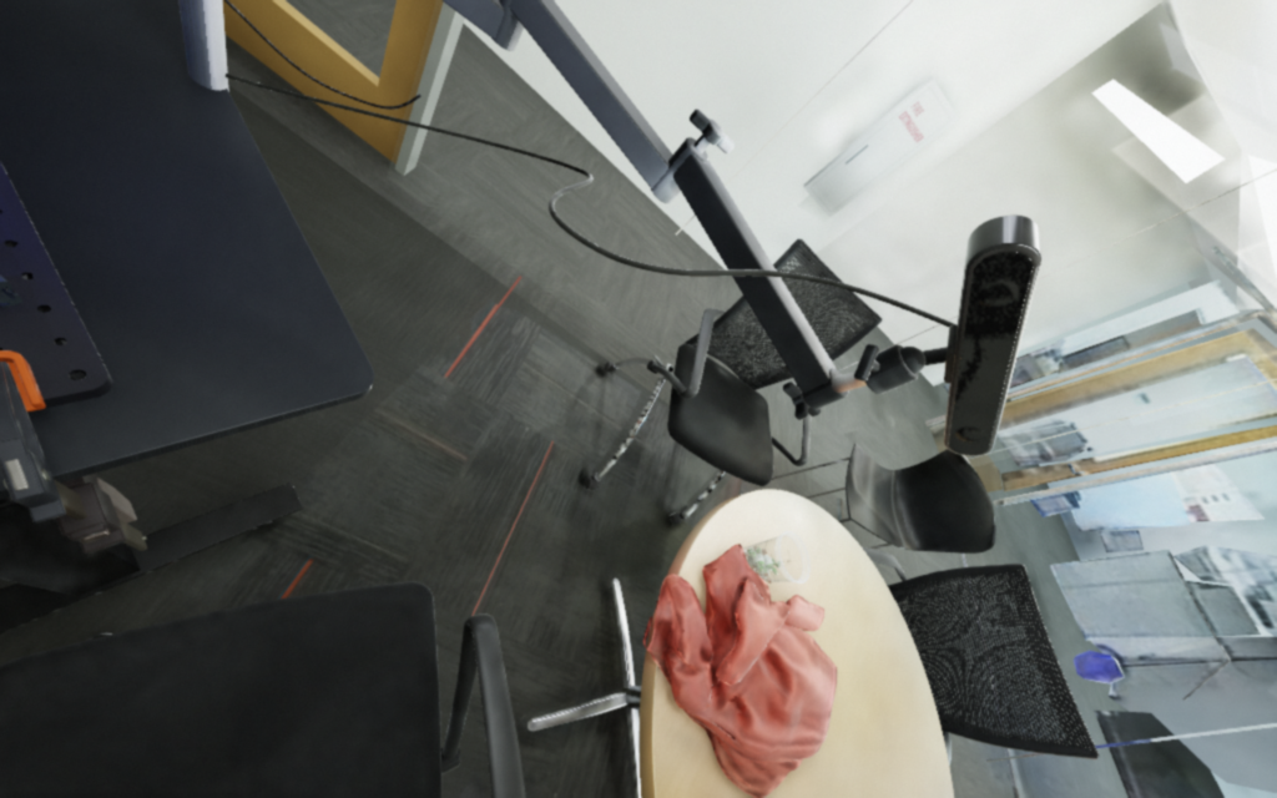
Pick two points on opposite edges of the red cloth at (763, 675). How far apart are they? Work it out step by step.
True size ~ 33.1 cm
Opposite edges: (705, 591), (816, 752)
Size in pixels = sqrt((816 - 705)**2 + (752 - 591)**2) = 196 px
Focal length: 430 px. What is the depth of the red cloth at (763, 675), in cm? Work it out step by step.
Distance from the camera = focal length * true size / size in pixels = 430 * 33.1 / 196 = 72.6 cm
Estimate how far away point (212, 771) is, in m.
0.528
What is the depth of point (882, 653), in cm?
104.8
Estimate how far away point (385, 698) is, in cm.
64.7
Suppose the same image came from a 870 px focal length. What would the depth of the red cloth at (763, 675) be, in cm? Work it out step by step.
Distance from the camera = focal length * true size / size in pixels = 870 * 33.1 / 196 = 146.9 cm
